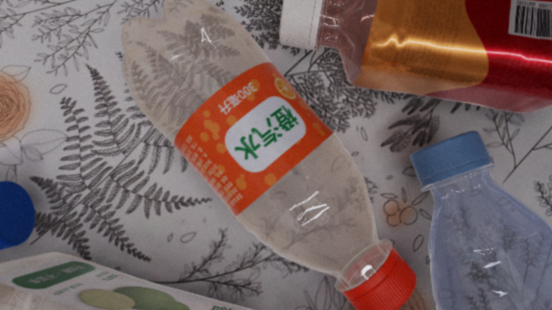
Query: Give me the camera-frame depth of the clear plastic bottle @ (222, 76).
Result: 144 mm
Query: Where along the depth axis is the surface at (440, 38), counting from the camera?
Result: 149 mm
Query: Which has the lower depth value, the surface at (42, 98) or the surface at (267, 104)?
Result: the surface at (267, 104)
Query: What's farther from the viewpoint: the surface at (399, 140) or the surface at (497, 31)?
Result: the surface at (399, 140)
